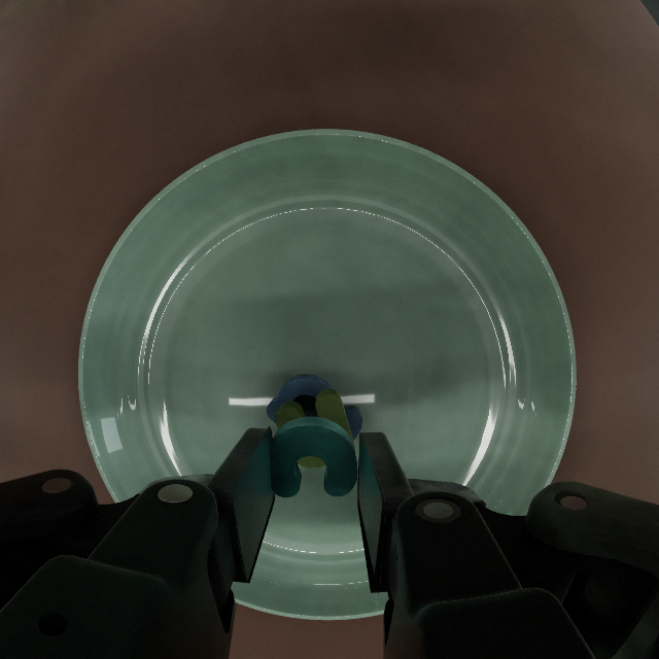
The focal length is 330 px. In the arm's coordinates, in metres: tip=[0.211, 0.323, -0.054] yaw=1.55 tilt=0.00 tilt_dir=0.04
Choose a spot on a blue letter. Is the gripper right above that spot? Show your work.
Blue letter: pixel (302, 386)
Spot straight below the gripper: (316, 424)
Error right in the picture ≈ -0.004 m
Error up in the picture ≈ 0.015 m
Picture right, in the arm's axes = (cos(yaw), sin(yaw)) = (cos(1.55), sin(1.55)) = (0.021, 1.000)
Picture up, in the arm's axes = (-sin(yaw), cos(yaw)) = (-1.000, 0.021)
Move = error right × picture right + error up × picture up = -0.004 × (0.021, 1.000) + 0.015 × (-1.000, 0.021) = (-0.015, -0.004) m
New position = tip + move = (0.211, 0.323) + (-0.015, -0.004) = (0.196, 0.319) m
Distance to move = √((-0.015)² + (-0.004)²) = 0.016 m
Lined up (within 0.02 m)? 0.016 < 0.02, so yes
